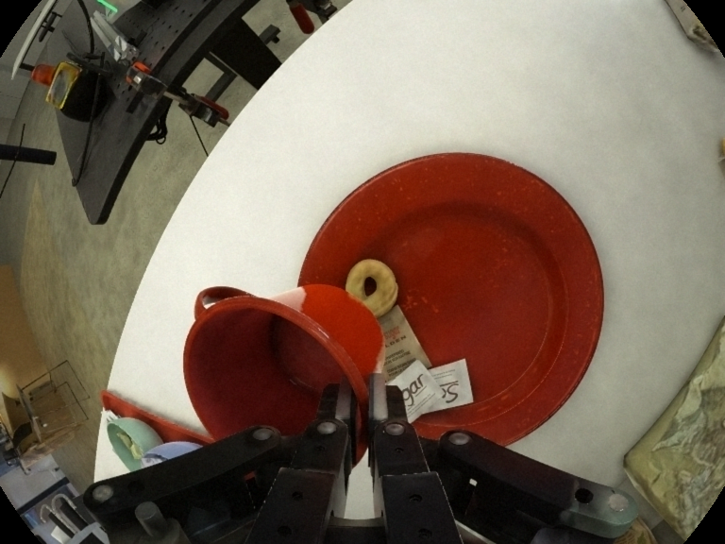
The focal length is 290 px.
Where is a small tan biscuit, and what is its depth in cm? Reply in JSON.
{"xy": [386, 289], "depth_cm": 21.4}
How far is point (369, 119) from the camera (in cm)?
22.0
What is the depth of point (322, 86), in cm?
22.3
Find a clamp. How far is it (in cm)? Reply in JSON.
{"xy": [187, 102], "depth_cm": 25.1}
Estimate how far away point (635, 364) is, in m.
0.196
